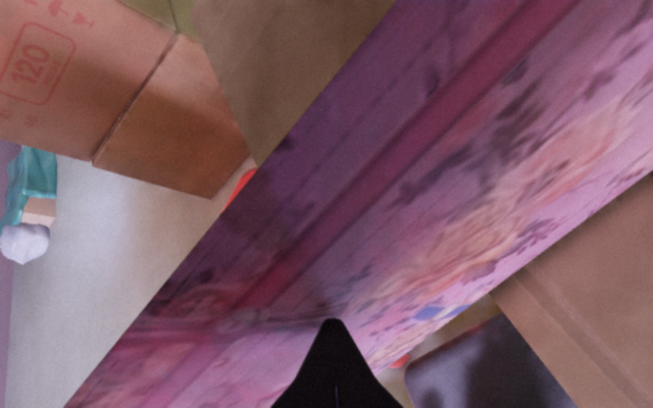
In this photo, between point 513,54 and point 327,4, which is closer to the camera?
point 513,54

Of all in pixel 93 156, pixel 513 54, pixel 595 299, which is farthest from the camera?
pixel 93 156

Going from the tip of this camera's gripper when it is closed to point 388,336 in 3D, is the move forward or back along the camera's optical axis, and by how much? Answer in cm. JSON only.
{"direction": "forward", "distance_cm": 4.9}

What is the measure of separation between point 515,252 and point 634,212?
0.050 metres

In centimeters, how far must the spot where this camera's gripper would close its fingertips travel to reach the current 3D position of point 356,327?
2.2

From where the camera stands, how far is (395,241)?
96 millimetres

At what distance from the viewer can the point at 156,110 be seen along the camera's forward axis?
1.353 meters

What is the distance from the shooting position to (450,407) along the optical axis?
74.1 cm

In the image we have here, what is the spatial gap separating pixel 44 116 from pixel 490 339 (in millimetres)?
1311

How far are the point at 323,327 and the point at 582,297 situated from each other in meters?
0.120

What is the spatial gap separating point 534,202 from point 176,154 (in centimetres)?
153.1

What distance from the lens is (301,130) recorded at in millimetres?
55

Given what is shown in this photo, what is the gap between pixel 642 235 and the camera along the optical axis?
0.159m

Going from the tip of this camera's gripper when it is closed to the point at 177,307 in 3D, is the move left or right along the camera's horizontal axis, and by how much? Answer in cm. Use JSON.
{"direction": "left", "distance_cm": 2.8}

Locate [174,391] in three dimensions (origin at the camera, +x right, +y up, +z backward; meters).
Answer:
(-0.037, -0.045, -0.103)

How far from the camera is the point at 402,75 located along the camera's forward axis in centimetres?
5.6

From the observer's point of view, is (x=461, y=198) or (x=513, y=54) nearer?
(x=513, y=54)

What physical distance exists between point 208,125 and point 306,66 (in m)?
1.237

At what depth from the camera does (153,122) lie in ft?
4.544

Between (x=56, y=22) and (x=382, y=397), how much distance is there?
1293mm

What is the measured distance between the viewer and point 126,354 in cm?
7.8

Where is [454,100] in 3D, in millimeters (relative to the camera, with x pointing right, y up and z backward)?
(20, 16, -65)

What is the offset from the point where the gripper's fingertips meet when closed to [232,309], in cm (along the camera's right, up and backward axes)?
(-2.0, 1.5, 3.0)

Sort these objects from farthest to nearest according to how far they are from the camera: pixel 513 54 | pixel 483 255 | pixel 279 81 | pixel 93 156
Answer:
1. pixel 93 156
2. pixel 279 81
3. pixel 483 255
4. pixel 513 54

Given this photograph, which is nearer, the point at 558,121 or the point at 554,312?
the point at 558,121

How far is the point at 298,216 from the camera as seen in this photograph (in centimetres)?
7.0

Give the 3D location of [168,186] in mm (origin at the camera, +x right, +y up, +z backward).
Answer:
(-602, 68, -1630)
